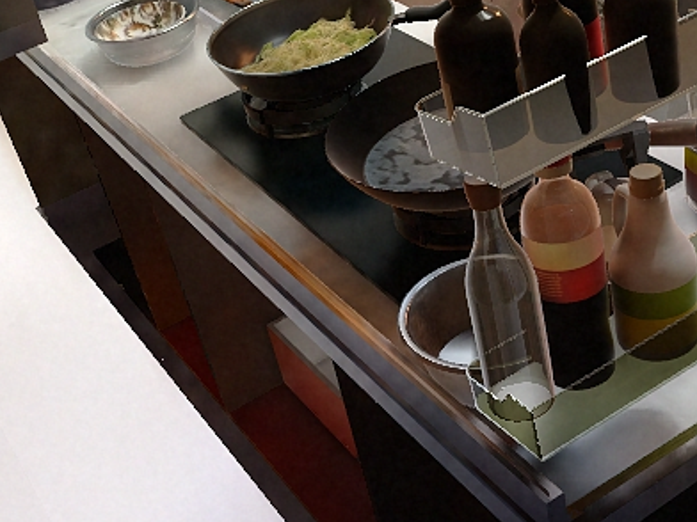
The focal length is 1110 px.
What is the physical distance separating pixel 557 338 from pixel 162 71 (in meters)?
1.27

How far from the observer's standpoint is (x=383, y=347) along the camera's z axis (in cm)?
125.5

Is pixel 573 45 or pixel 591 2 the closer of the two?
pixel 573 45

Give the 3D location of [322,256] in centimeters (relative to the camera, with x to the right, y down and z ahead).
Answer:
(-3.5, -0.6, 152.0)

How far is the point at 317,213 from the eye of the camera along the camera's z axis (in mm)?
1587

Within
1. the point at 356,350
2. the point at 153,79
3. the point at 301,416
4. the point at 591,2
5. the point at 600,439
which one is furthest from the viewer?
the point at 301,416

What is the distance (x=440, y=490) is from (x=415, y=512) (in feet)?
0.16

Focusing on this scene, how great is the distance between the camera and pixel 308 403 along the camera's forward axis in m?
2.24

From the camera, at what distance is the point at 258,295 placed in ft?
7.28

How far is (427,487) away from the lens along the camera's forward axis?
5.474 feet

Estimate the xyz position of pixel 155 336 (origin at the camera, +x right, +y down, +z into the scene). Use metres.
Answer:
(-0.483, 0.189, 2.788)

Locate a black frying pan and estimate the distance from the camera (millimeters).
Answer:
[290,6], 1919 millimeters

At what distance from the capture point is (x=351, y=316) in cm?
130.5

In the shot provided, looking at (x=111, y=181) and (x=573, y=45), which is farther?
(x=111, y=181)

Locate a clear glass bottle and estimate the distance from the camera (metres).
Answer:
(505, 316), 0.996 metres

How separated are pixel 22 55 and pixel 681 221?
59.36 inches

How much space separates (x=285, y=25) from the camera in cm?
192.2

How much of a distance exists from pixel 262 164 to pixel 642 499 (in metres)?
0.86

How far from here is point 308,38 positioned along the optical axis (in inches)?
74.58
